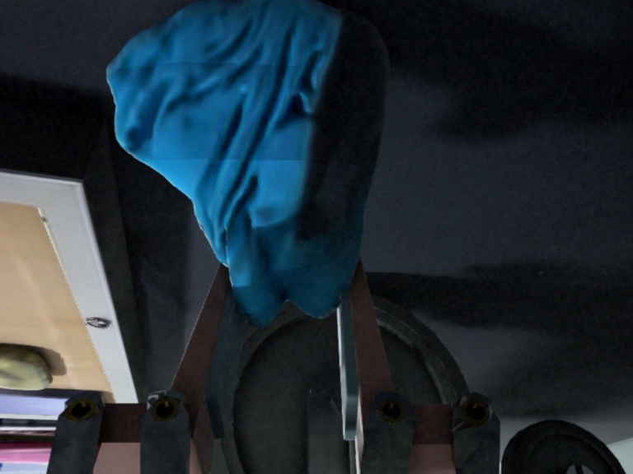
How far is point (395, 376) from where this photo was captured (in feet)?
0.937

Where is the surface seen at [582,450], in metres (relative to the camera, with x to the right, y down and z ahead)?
(0.368, 0.296, 0.638)

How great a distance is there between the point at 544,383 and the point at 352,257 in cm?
51.6

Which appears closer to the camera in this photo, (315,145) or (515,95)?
(315,145)

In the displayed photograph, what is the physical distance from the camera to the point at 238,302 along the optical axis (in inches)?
5.43

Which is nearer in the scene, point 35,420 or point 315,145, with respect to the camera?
point 315,145

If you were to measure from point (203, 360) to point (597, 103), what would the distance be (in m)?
0.196

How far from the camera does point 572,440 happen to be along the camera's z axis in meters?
0.645

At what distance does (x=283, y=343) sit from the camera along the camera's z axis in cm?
29.1

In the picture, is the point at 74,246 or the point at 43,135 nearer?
the point at 43,135

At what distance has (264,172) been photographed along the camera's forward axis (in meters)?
0.140

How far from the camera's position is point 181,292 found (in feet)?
1.138

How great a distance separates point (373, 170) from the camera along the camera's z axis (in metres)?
0.150

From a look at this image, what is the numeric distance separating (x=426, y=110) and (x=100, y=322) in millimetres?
233

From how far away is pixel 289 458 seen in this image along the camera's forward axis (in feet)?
0.828

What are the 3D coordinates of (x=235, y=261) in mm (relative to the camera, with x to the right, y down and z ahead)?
(-24, 7, 138)

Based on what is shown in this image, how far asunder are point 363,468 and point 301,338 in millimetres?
206

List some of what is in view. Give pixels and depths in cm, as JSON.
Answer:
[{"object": "blue rag", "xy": [296, 191], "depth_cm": 14.1}, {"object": "paint brush", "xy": [29, 368], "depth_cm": 33.3}]
